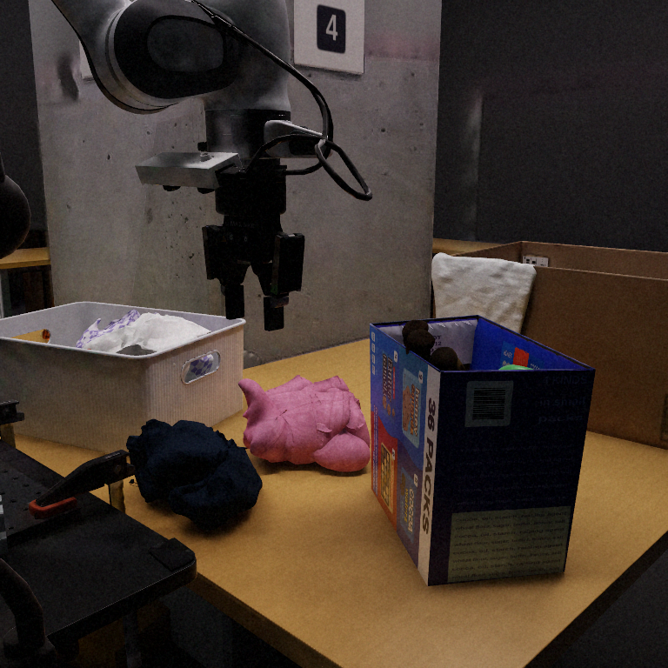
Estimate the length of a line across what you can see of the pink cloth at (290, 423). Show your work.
True span ≈ 17.2 cm
Edges: (247, 423), (366, 423)
Apparent span = 366 − 247 = 119 px
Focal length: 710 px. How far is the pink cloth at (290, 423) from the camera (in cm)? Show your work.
Distance = focal length × true span / apparent span = 710 × 17.2 / 119 = 102.6 cm
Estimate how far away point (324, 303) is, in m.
1.68
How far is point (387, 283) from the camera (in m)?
1.84
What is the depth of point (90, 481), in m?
0.71
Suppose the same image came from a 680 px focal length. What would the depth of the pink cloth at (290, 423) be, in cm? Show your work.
Distance = focal length × true span / apparent span = 680 × 17.2 / 119 = 98.3 cm
